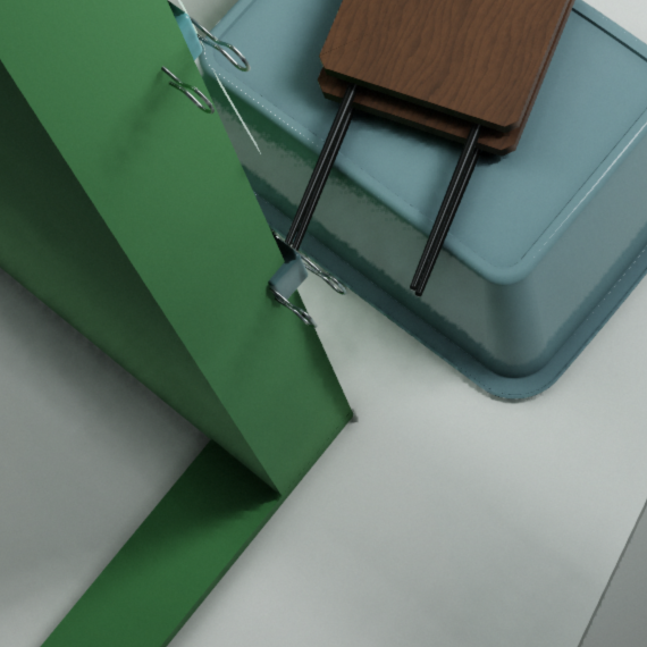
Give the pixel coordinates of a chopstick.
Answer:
(332, 137)

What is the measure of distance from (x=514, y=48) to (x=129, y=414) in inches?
12.58

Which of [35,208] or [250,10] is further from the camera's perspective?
[250,10]

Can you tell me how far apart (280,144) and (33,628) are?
31.6 centimetres

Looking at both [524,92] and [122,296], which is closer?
[122,296]

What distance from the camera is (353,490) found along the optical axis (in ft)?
4.261

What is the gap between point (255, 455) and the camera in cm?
120.3

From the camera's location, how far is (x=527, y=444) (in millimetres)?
1295

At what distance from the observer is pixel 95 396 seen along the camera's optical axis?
133.4cm

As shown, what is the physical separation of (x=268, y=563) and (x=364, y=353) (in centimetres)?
13.7

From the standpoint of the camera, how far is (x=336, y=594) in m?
1.282

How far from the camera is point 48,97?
0.762 meters

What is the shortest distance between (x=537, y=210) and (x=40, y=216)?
0.344m

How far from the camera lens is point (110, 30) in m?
0.770

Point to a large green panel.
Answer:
(52, 140)

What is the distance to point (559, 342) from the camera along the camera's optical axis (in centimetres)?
129.9

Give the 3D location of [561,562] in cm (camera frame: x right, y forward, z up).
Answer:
(13.6, 127.3, -13.7)

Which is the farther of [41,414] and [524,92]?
[41,414]

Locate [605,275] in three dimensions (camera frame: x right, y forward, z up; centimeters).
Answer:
(16.5, 129.8, 2.8)
